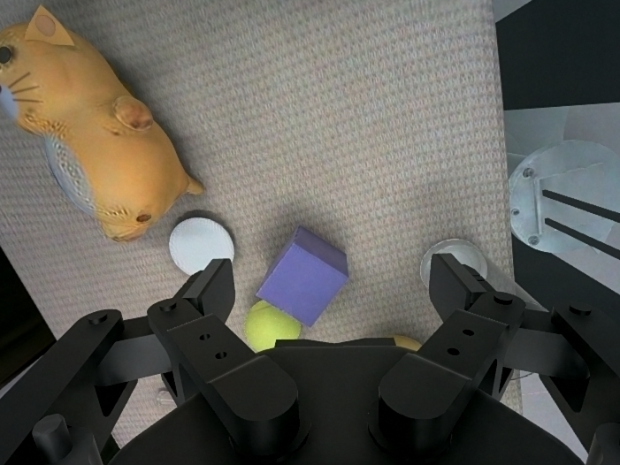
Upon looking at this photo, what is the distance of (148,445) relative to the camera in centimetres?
6.1

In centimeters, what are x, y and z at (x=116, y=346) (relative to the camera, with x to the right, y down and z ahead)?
(-5.5, 3.3, 9.9)

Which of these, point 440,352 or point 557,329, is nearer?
point 440,352

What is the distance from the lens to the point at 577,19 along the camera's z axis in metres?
0.392

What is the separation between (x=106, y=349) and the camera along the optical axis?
0.305 feet

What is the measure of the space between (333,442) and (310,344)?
3.0 cm

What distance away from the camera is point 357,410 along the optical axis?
0.218ft

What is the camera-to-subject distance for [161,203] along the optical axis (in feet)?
1.089

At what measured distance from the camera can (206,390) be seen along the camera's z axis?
0.223 feet

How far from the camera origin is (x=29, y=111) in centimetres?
30.0

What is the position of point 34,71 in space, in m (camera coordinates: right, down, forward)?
(-0.224, -0.131, 0.288)

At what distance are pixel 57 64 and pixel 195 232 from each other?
194 millimetres

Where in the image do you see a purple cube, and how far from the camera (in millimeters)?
[308, 265], 344 millimeters

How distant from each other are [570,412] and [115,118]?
0.353 metres

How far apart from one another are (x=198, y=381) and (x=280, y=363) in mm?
19

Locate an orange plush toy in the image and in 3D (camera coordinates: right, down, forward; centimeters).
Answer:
(73, 115), at (-20.2, -10.0, 30.2)

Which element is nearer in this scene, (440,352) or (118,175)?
(440,352)

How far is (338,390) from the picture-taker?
0.072m

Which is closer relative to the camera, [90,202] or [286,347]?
[286,347]
